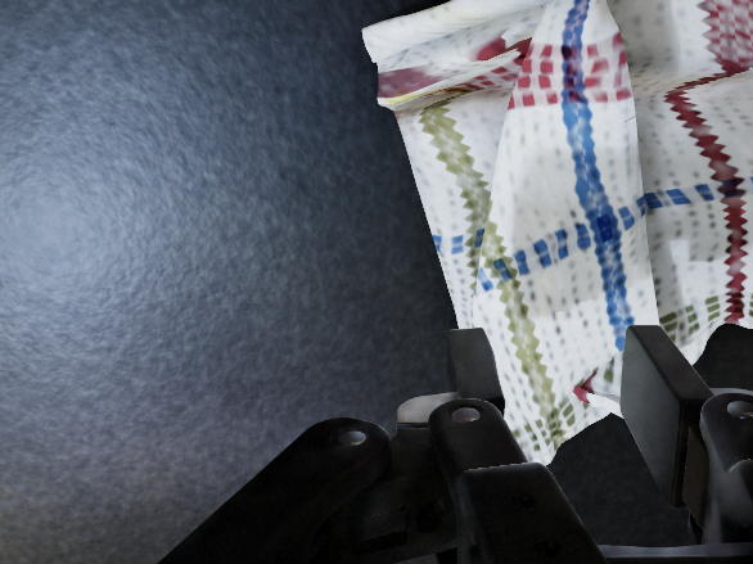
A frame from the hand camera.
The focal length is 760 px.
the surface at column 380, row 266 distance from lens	24.3 centimeters
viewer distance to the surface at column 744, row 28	21.6 centimeters
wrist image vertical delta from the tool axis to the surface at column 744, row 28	up by 7.0 centimeters
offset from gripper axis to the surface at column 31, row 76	left by 14.0 centimeters, up by 5.7 centimeters
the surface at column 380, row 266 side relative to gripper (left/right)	left
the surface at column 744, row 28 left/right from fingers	right by 6.5 centimeters
